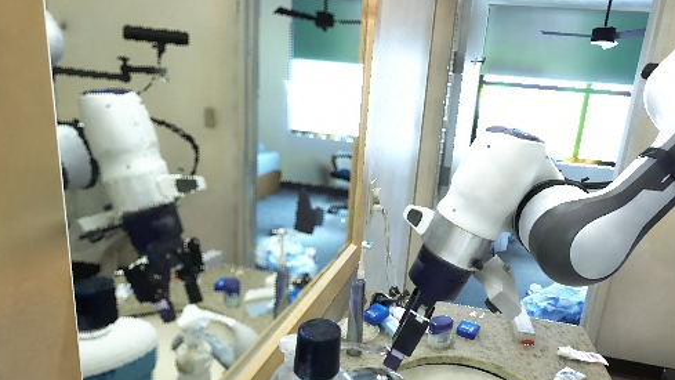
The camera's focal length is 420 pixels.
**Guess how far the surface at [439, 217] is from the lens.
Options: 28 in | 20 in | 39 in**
20 in

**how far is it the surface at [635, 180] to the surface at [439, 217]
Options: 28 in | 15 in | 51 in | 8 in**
8 in

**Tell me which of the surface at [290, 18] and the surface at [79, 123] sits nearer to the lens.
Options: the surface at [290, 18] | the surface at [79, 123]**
the surface at [79, 123]

